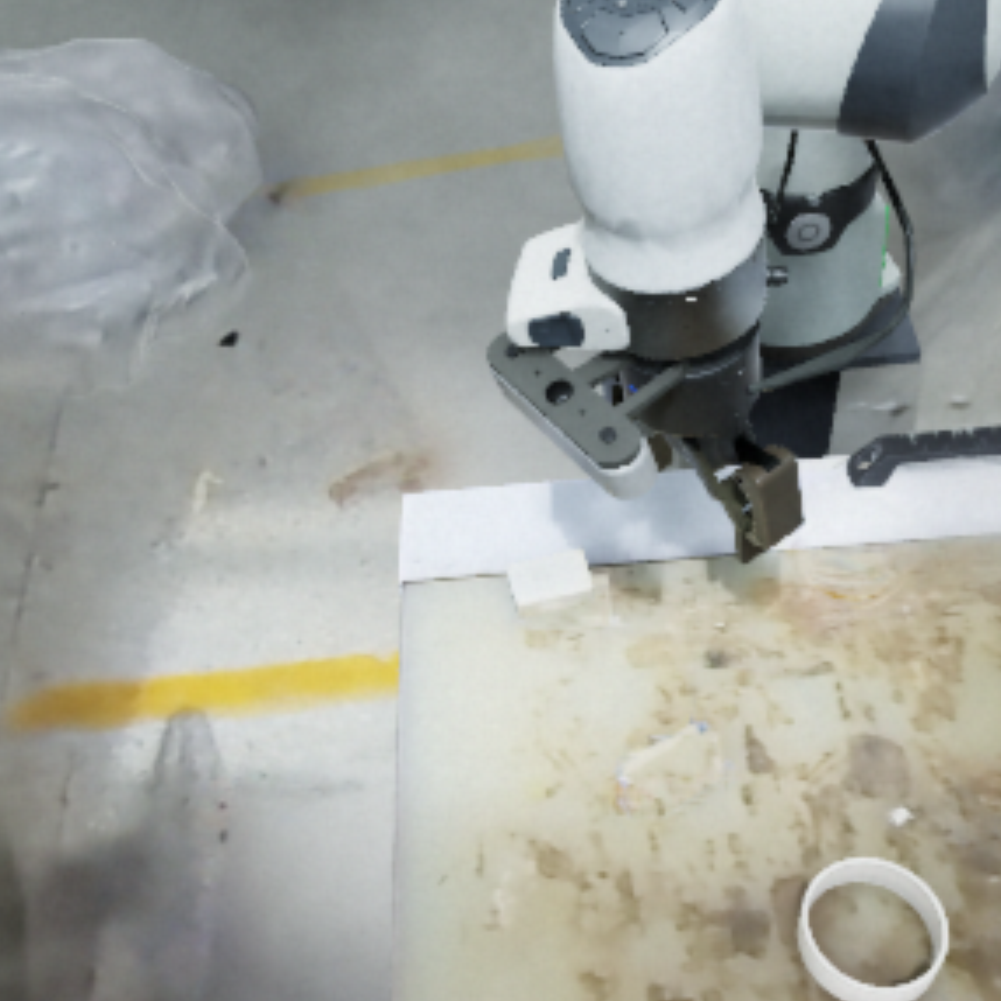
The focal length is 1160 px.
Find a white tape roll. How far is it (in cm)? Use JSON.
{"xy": [883, 873], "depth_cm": 71.0}
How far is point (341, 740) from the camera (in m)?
1.906
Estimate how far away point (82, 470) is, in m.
2.396
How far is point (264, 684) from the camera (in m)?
1.998
